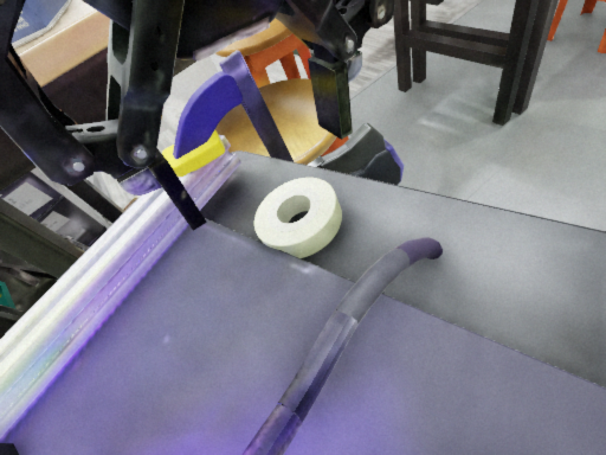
### What's the camera depth reading for the spot at [514, 377]? I need it in centimeters. Roughly is fine.
11 cm

### Depth ordering question: the spot at [532, 197] in front of the spot at [255, 149] relative to the camera? Yes or no?
no

### Kindly provide the distance between the spot at [255, 149] and the spot at [514, 377]. I need it in centimeters. Roughly is fine.
62 cm

### What's the z-distance of the spot at [455, 140] from the camera? I need it in centimeters. Roughly is fine.
138 cm

### checking depth order, the spot at [131, 132] or the spot at [155, 319] nearer the camera?
the spot at [131, 132]

### Tell me how far into the scene the spot at [301, 392] sits, measured from the camera. I need it in centimeters. Roughly is fine.
10 cm

